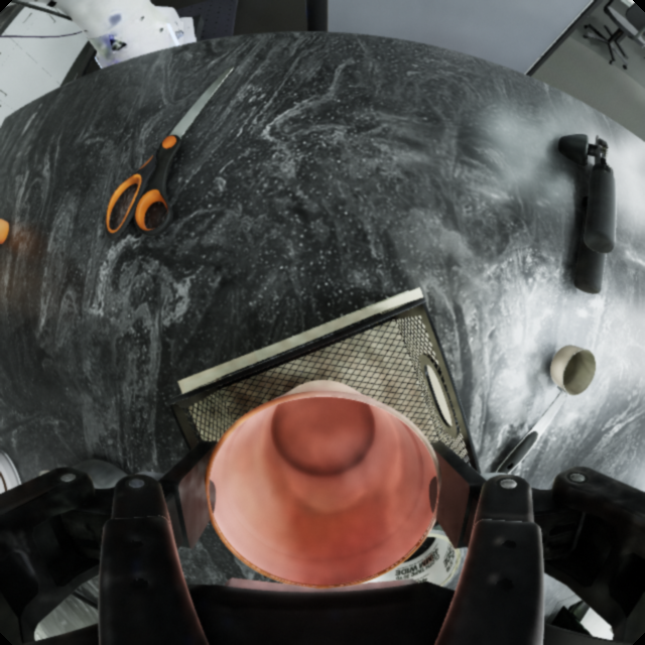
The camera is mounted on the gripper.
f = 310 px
3D distance between the measuring scoop near (571, 372) and the scissors near (140, 203)	42.3 cm.
the large pinkish-red cup near (307, 517) minus the spot at pixel (462, 528) depth	5.9 cm.
which nearer the spot at pixel (220, 0) vs the scissors near (140, 203)	The scissors near (140, 203).
the spot at pixel (599, 510) z distance from camera	3.7 cm.
proximity winner the spot at pixel (404, 400) vs the measuring scoop near (571, 372)	The spot at pixel (404, 400).
